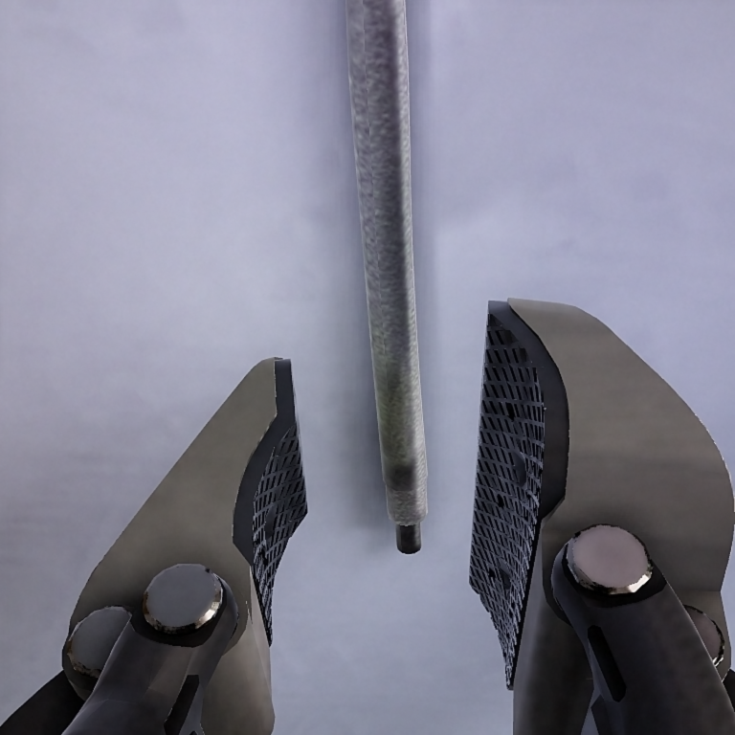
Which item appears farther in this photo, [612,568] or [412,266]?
[412,266]

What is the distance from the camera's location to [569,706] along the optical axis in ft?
0.293

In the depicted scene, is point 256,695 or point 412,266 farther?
point 412,266

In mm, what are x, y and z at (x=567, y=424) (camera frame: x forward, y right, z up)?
(85, 21, -6)

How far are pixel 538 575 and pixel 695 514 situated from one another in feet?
0.057

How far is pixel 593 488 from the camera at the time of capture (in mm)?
84

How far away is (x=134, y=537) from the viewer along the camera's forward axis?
0.098 meters

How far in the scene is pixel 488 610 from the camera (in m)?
0.134

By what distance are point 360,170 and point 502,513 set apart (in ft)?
0.211

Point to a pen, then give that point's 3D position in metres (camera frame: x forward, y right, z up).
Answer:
(406, 507), at (0.180, 0.009, -0.031)

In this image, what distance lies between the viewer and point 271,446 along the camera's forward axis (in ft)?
0.352

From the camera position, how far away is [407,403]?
165 millimetres

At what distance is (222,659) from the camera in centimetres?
8.4

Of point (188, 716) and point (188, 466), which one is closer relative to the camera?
point (188, 716)

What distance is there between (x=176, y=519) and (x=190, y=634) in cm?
2.2

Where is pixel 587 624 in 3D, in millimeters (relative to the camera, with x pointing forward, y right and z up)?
(75, 20, -24)

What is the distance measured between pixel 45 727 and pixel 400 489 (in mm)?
100

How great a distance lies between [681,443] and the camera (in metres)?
0.083
